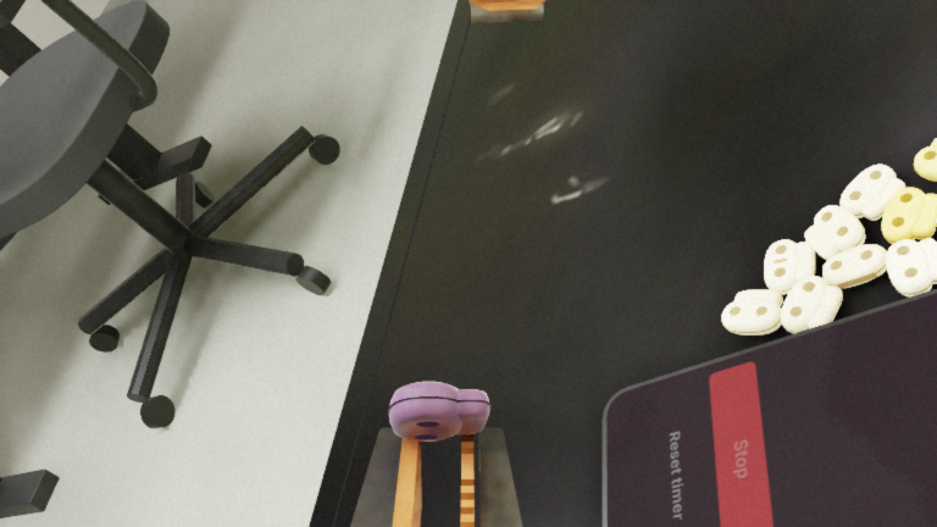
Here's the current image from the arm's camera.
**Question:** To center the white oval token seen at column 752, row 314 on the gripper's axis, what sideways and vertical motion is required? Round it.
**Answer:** right 9 centimetres / down 3 centimetres

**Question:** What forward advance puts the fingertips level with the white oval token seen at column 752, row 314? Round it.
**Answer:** 15 centimetres

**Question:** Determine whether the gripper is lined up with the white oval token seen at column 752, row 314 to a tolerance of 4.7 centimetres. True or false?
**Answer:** false

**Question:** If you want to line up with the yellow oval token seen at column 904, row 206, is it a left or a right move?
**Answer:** right

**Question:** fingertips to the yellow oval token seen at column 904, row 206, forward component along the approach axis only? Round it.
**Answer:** 15 centimetres

